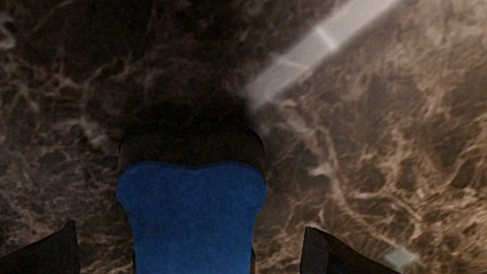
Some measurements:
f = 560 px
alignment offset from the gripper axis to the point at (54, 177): 41 millimeters to the left, 18 millimeters up.
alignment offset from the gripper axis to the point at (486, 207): 93 millimeters to the right, 5 millimeters up.
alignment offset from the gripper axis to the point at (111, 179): 24 millimeters to the left, 17 millimeters up.
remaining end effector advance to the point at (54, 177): 9 millimeters.
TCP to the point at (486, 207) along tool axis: 15 millimeters.
